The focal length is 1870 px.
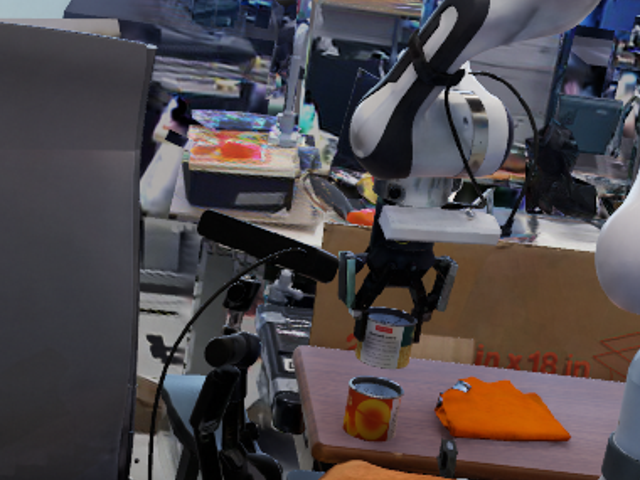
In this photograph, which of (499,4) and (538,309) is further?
(538,309)

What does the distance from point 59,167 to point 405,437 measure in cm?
55.0

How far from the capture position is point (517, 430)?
7.494 ft

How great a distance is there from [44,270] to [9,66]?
26.0cm

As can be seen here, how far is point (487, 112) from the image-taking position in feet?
6.664

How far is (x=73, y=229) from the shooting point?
7.674 feet

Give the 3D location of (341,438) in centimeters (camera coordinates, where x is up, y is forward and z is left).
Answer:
(-23.4, 220.5, -2.4)

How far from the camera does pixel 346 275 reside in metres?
2.158

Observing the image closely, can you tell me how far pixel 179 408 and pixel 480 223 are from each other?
1.327 ft

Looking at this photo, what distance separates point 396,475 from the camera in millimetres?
1917

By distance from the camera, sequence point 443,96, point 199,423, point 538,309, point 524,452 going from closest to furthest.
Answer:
point 199,423, point 443,96, point 524,452, point 538,309

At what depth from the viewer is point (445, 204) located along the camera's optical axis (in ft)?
7.186

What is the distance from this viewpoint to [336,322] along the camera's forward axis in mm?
2522

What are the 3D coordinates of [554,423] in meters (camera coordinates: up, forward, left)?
(-0.225, 2.314, -0.287)

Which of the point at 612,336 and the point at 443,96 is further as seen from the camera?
the point at 612,336

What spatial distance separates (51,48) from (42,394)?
0.436 meters

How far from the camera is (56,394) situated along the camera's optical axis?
91.66 inches

